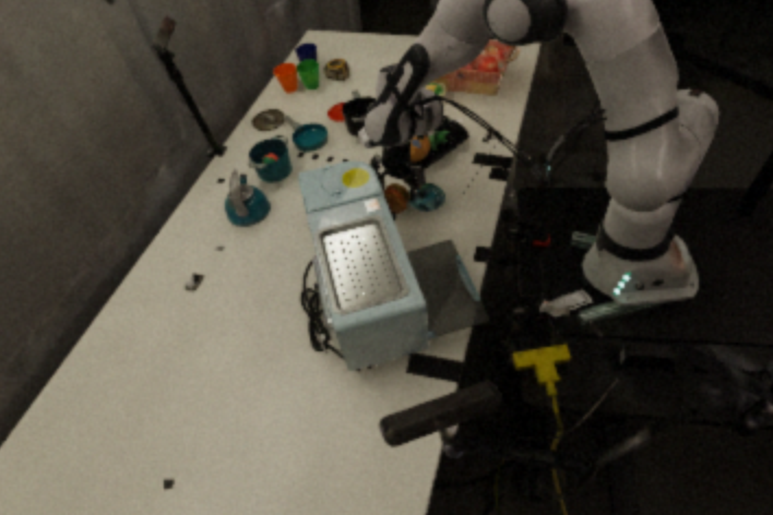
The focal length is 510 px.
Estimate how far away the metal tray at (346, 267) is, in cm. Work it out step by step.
Real size: about 15.0 cm
Edges: (323, 274), (395, 255)
Size in the image = sqrt((395 - 323)^2 + (274 - 255)^2) = 74 px
Distance = focal length * real size / size in the image = 510 * 15.0 / 74 = 103.4 cm
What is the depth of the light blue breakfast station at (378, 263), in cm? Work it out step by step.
Real size: about 47.6 cm
Edges: (336, 163), (416, 350)
Size in the image = sqrt((416 - 336)^2 + (350 - 163)^2) = 203 px
Distance = focal length * real size / size in the image = 510 * 47.6 / 203 = 119.6 cm
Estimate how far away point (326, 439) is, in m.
1.024
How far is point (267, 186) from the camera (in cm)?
150.8
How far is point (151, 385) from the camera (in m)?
1.147
